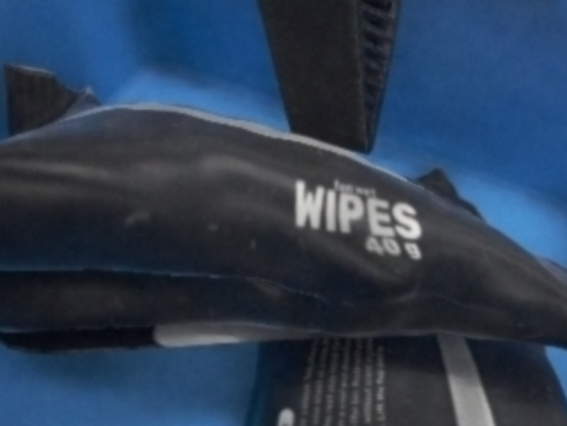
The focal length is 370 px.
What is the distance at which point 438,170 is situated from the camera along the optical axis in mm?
128

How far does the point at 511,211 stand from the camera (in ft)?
0.450

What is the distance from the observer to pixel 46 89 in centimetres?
10.5

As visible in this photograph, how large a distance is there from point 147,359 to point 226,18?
0.375 feet

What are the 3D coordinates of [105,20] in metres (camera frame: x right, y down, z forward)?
(-0.055, -0.061, 0.138)

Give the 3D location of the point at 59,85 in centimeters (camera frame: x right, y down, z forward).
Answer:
(-5.3, -3.1, 10.6)

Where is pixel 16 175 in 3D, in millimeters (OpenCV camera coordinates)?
(-25, -3, 42)

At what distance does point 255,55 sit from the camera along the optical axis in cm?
14.7

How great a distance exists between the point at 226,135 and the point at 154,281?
2.6cm

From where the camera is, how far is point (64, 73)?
129 millimetres

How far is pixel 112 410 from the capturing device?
93 mm

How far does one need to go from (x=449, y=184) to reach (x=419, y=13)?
5.7 centimetres

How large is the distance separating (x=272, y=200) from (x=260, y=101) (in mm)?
111

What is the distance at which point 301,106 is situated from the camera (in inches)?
4.03

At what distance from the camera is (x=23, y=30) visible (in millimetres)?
115

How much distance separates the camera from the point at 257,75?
0.151 meters

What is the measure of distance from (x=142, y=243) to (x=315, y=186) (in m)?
0.024
